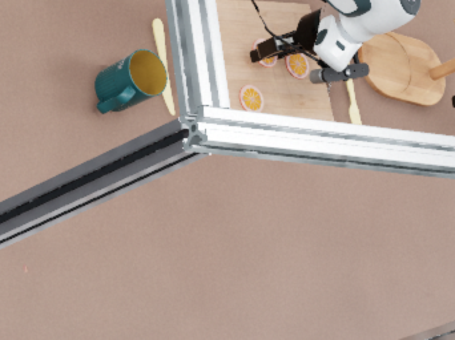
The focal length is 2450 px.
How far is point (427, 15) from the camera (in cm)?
472.6
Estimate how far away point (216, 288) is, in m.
4.123
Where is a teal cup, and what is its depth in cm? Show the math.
Position in the image: (117, 84)
Endpoints: (97, 94), (164, 65)
Size in the image = √((164 − 97)² + (94 − 65)²) = 73 px
Real size ≈ 12.2 cm
Distance from the camera = focal length × real size / size in the image = 2450 × 12.2 / 73 = 409.5 cm
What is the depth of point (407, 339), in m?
4.021
